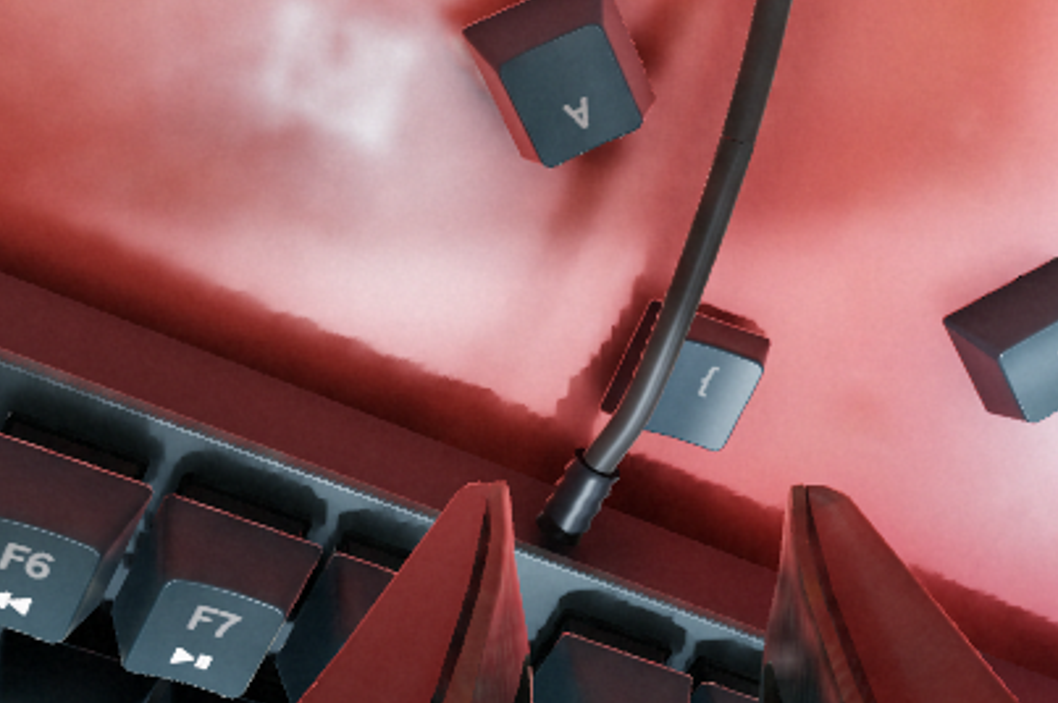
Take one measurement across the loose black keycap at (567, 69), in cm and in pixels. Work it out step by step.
Real size ≈ 1.8 cm
Edges: (496, 102), (632, 41)
Apparent size = √((632 - 496)² + (102 - 41)²) = 149 px
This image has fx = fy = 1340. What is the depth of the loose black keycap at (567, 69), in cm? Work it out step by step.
Depth = focal length × real size / apparent size = 1340 × 1.8 / 149 = 16.2 cm
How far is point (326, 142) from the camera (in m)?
0.162
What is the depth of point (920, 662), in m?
0.071
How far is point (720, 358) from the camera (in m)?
0.172
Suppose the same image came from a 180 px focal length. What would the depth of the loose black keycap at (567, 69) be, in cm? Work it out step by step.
Depth = focal length × real size / apparent size = 180 × 1.8 / 149 = 2.2 cm
